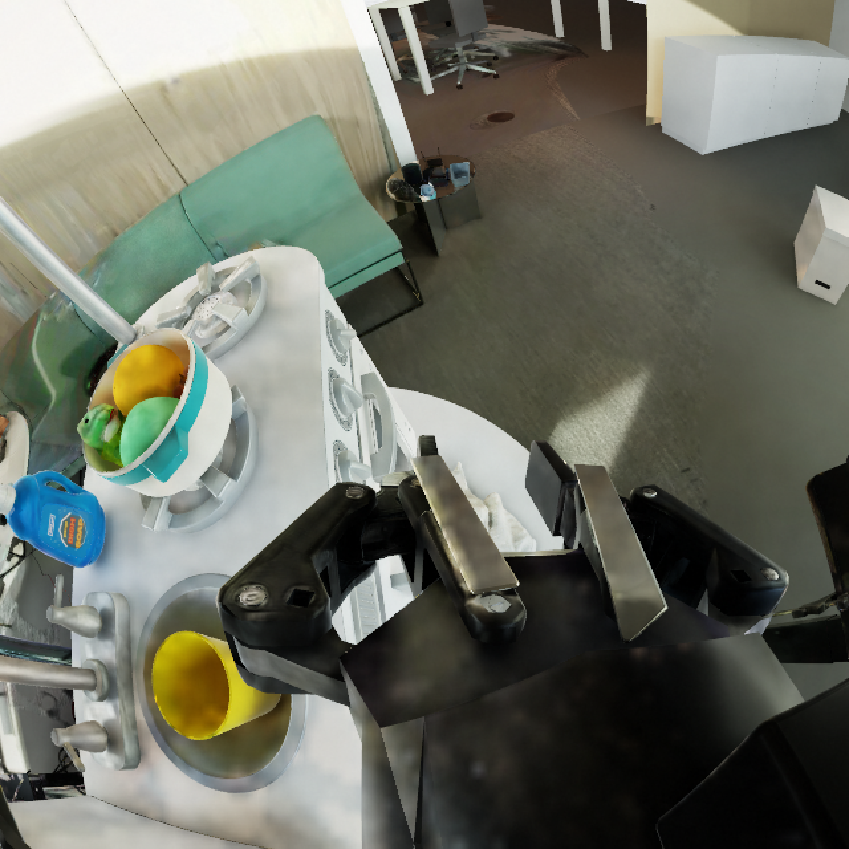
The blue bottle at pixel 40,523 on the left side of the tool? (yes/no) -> Yes
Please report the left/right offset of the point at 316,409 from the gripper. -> Left: 10.2 cm
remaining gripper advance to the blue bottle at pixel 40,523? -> 6.1 cm
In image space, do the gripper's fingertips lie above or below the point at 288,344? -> Below
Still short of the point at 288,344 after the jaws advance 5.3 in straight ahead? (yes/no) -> Yes
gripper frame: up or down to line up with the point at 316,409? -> Down
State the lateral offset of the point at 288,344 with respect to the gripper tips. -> Left: 13.7 cm
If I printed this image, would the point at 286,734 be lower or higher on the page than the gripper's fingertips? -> Lower
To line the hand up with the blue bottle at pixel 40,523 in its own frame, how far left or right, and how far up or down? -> Left: 33.8 cm, then down: 9.1 cm
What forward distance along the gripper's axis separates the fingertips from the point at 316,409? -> 15.4 cm
